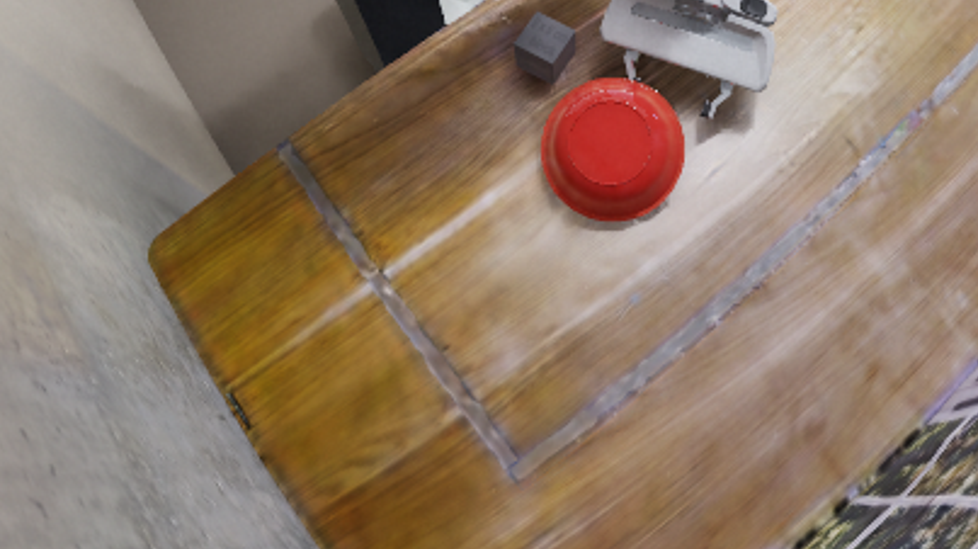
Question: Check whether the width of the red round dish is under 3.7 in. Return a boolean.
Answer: false

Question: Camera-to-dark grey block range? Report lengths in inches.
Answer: 33.8

